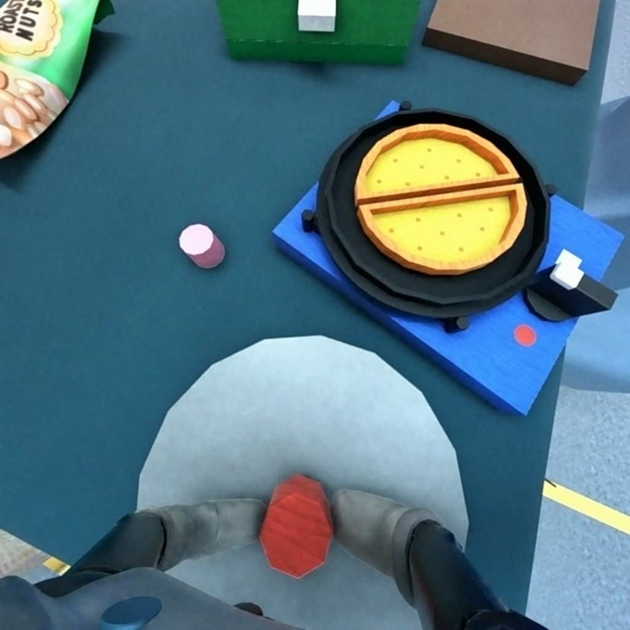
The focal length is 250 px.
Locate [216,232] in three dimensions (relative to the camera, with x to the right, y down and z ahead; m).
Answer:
(-0.083, -0.069, 0.208)

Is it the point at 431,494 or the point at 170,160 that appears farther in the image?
the point at 170,160

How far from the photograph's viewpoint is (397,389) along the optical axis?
13.2 centimetres

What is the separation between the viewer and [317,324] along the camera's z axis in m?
0.19

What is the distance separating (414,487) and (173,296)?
20.2cm

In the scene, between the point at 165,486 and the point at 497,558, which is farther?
the point at 497,558

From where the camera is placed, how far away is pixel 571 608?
751 millimetres

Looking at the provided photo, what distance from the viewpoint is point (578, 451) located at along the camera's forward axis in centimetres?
85.0

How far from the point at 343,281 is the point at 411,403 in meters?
0.09

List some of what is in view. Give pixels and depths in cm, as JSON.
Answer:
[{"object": "pink cylinder", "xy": [195, 235], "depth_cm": 18.2}, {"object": "pancake", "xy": [419, 219], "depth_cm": 16.4}]

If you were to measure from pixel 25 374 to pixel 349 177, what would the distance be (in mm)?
275

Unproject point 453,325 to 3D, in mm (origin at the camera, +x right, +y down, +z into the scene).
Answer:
(87, 7, 156)

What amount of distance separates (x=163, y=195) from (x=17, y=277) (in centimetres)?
13.0

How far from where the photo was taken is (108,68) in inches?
9.77

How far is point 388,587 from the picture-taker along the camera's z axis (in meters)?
0.11

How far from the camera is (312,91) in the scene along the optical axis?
0.24 m

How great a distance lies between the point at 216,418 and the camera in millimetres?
129

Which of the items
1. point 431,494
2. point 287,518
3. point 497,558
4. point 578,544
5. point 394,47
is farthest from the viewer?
point 578,544
